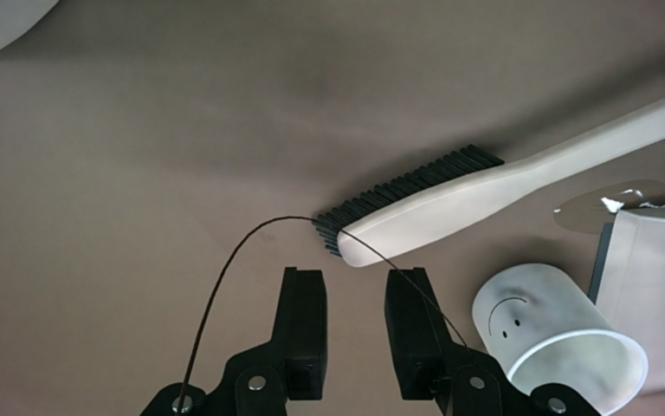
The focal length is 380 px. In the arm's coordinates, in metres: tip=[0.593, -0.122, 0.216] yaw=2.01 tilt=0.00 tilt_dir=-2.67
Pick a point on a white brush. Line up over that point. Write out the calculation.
White brush: pixel (435, 217)
Where the gripper would land: (345, 170)
Offset right in the image ~ 0.058 m
Offset up in the image ~ -0.015 m
Image right, in the arm's axes = (cos(yaw), sin(yaw)) = (cos(2.01), sin(2.01)) = (-0.425, 0.905)
Image up, in the arm's axes = (-sin(yaw), cos(yaw)) = (-0.905, -0.425)
Move = offset right * image right + offset up * image up = 0.058 * (-0.425, 0.905) + (-0.015) * (-0.905, -0.425) = (-0.011, 0.059) m
Target = tip + move = (0.593, -0.122) + (-0.011, 0.059) = (0.582, -0.063) m
Distance to move = sqrt((-0.011)**2 + 0.059**2) = 0.060 m
Lined up before the move (within 0.02 m)? 0.060 >= 0.02, so no
